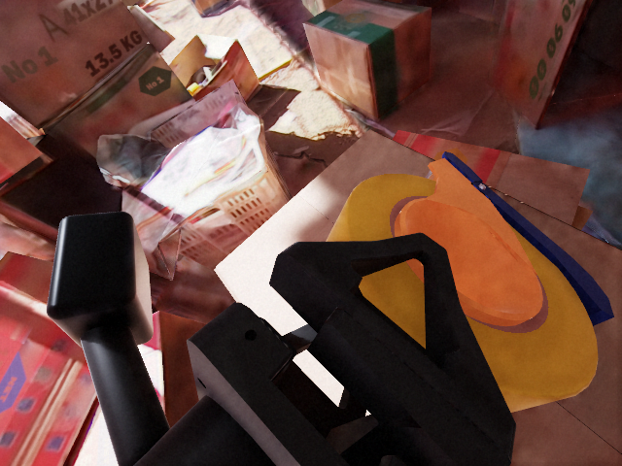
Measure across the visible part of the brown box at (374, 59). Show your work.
Real size ≈ 46.9 cm
Edges: (314, 59), (429, 59)
Size in the image = 429 - 314 = 115 px
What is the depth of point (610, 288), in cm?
20.9
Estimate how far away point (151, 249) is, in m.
0.665
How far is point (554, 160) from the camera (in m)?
0.740
